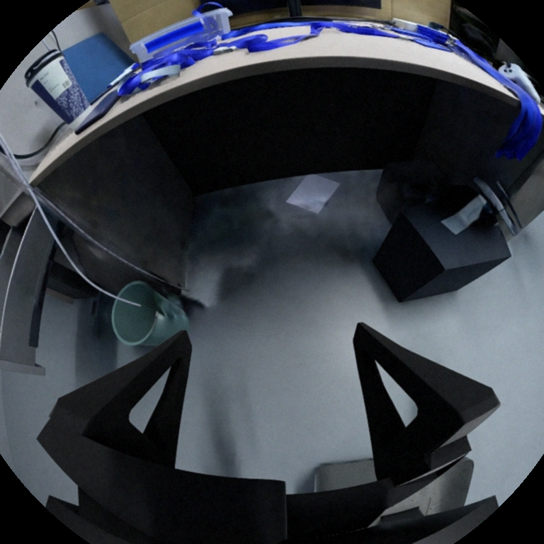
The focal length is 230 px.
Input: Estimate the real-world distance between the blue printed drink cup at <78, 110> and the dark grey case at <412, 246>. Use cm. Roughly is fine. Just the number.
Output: 86
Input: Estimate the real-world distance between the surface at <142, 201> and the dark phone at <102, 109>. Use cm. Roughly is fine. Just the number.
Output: 47
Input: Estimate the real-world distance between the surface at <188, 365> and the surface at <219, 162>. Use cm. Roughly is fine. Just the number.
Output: 101
